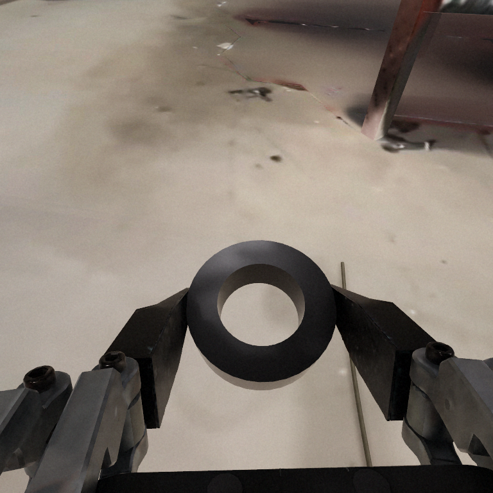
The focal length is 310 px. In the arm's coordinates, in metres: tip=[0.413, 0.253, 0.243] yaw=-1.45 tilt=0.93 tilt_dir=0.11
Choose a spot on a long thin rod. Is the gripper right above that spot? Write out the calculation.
Long thin rod: at (366, 441)
Spot straight below the gripper: (248, 418)
Gap right in the image ≈ 0.136 m
Gap up in the image ≈ -0.029 m
Image right, in the arm's axes = (cos(yaw), sin(yaw)) = (cos(-1.45), sin(-1.45)) = (0.121, -0.993)
Image up, in the arm's axes = (-sin(yaw), cos(yaw)) = (0.993, 0.121)
Move = gap right · image right + gap up · image up = 0.136 · (0.121, -0.993) + (-0.029) · (0.993, 0.121) = (-0.012, -0.139) m
Goal = tip + move = (0.413, 0.253) + (-0.012, -0.139) = (0.401, 0.114) m
Length of the move = √((-0.012)² + (-0.139)²) = 0.140 m
Lined up (within 0.02 m)? 0.140 ≥ 0.02, so no
